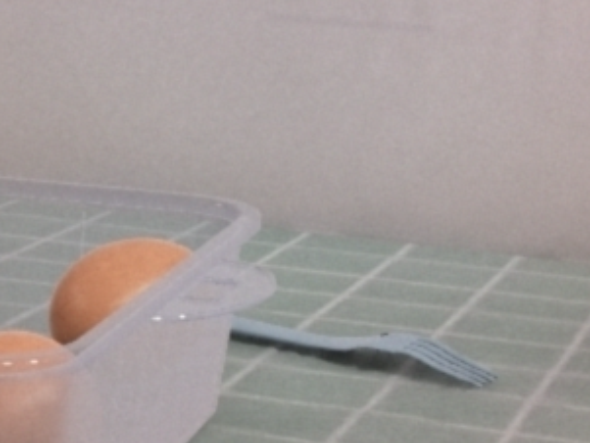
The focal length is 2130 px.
Looking through the camera, the blue fork seen at column 457, row 369 is about 28.2 inches away.
Looking through the camera, the surface at column 508, row 238 is about 36.6 inches away.
Looking through the camera, the surface at column 369, row 255 is about 36.0 inches away.
Looking through the camera, the surface at column 557, row 69 is about 35.9 inches away.
Looking through the camera, the surface at column 208, row 32 is about 37.6 inches away.
